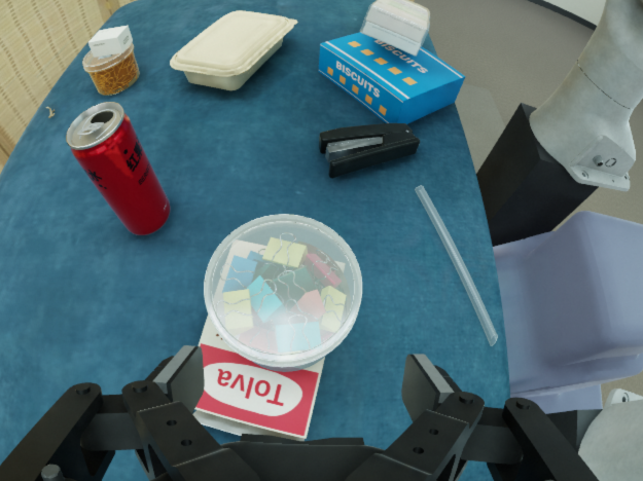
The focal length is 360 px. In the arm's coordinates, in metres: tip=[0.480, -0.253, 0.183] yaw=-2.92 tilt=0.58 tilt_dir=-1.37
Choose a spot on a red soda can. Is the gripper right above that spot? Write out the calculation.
Red soda can: pixel (137, 205)
Spot straight below the gripper: (300, 391)
Error right in the image ≈ -0.162 m
Error up in the image ≈ 0.158 m
Image right, in the arm's axes = (cos(yaw), sin(yaw)) = (cos(-2.92), sin(-2.92)) = (-0.976, -0.220)
Image up, in the arm's axes = (-sin(yaw), cos(yaw)) = (0.220, -0.976)
Move = error right × image right + error up × image up = -0.162 × (-0.976, -0.220) + 0.158 × (0.220, -0.976) = (0.193, -0.119) m
Target = tip + move = (0.480, -0.253) + (0.193, -0.119) = (0.673, -0.372) m
Distance to move = √(0.193² + (-0.119)²) = 0.227 m
Lined up (within 0.02 m)? 0.227 ≥ 0.02, so no
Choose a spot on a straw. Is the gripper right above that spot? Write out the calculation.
Straw: pixel (435, 216)
Spot straight below the gripper: (300, 391)
Error right in the image ≈ 0.141 m
Error up in the image ≈ 0.190 m
Image right, in the arm's axes = (cos(yaw), sin(yaw)) = (cos(-2.92), sin(-2.92)) = (-0.976, -0.220)
Image up, in the arm's axes = (-sin(yaw), cos(yaw)) = (0.220, -0.976)
Move = error right × image right + error up × image up = 0.141 × (-0.976, -0.220) + 0.190 × (0.220, -0.976) = (-0.096, -0.216) m
Target = tip + move = (0.480, -0.253) + (-0.096, -0.216) = (0.384, -0.469) m
Distance to move = √((-0.096)² + (-0.216)²) = 0.236 m
Lined up (within 0.02 m)? 0.236 ≥ 0.02, so no
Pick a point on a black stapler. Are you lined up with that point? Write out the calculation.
Black stapler: pixel (361, 140)
Spot straight below the gripper: (300, 391)
Error right in the image ≈ 0.060 m
Error up in the image ≈ 0.284 m
Image right, in the arm's axes = (cos(yaw), sin(yaw)) = (cos(-2.92), sin(-2.92)) = (-0.976, -0.220)
Image up, in the arm's axes = (-sin(yaw), cos(yaw)) = (0.220, -0.976)
Move = error right × image right + error up × image up = 0.060 × (-0.976, -0.220) + 0.284 × (0.220, -0.976) = (0.004, -0.290) m
Target = tip + move = (0.480, -0.253) + (0.004, -0.290) = (0.484, -0.543) m
Distance to move = √(0.004² + (-0.290)²) = 0.290 m
Lined up (within 0.02 m)? 0.290 ≥ 0.02, so no
